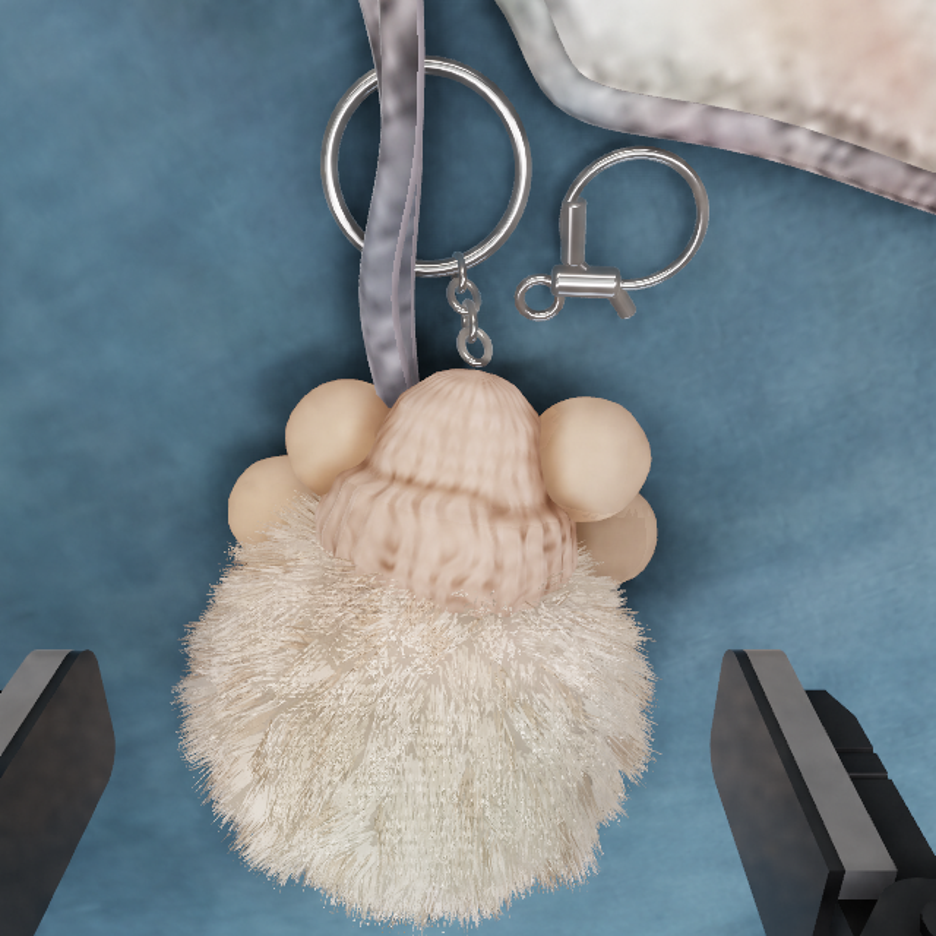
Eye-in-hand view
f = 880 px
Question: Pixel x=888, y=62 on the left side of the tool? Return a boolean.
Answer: False

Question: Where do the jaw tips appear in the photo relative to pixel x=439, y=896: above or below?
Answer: Above.

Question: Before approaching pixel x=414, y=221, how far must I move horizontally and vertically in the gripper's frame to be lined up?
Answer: Right by 1 mm, up by 61 mm.

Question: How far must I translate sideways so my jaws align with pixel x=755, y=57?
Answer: Right by 45 mm.

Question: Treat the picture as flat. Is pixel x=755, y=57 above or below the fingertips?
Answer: Above.

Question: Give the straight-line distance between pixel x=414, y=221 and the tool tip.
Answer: 64 mm.

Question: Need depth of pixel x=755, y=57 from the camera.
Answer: 113 mm.

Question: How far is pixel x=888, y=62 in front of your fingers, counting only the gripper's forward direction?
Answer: 23 mm.

